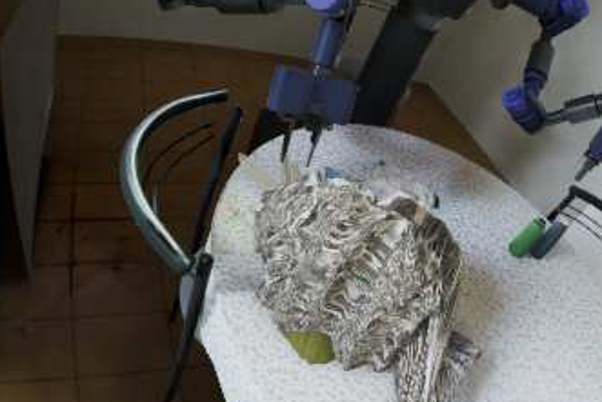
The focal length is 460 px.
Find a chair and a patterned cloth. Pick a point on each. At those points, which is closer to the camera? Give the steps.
Chair: at (177, 108), depth: about 79.8 cm
Patterned cloth: at (344, 253), depth: about 56.3 cm
Comparison: 56.3 < 79.8
Answer: patterned cloth
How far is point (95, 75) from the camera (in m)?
2.136
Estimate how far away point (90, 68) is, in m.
2.163
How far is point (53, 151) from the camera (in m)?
1.696
